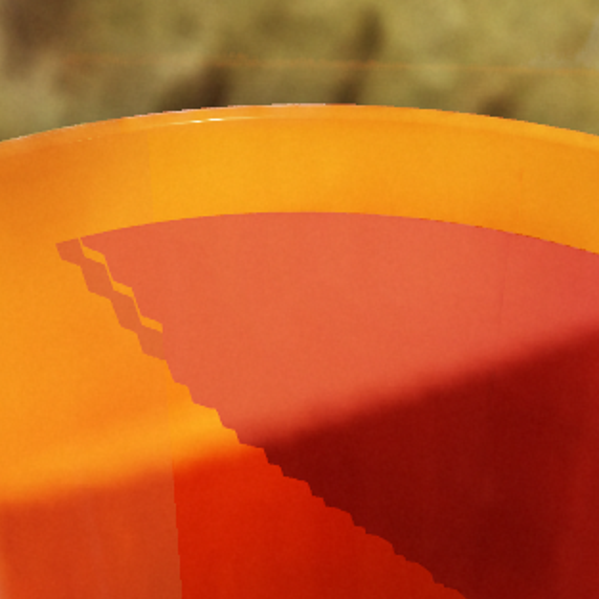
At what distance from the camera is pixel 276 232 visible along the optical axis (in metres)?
0.10

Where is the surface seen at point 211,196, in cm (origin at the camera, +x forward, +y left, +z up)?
(9.7, 0.8, 0.9)

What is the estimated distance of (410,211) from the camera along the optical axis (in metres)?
0.10

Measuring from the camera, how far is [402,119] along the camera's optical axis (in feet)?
0.32

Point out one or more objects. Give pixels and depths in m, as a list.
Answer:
- red cup (498, 427): 0.102 m

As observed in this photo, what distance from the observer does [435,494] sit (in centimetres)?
10.8

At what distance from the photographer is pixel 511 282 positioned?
0.10 m

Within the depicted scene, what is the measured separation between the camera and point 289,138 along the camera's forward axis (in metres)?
0.10

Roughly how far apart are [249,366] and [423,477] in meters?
0.02

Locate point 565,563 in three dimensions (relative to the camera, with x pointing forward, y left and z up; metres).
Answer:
(0.103, -0.024, -0.024)

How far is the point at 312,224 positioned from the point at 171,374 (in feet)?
0.06

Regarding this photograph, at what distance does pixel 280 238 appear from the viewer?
10.0 cm

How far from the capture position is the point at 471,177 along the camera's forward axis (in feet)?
0.32
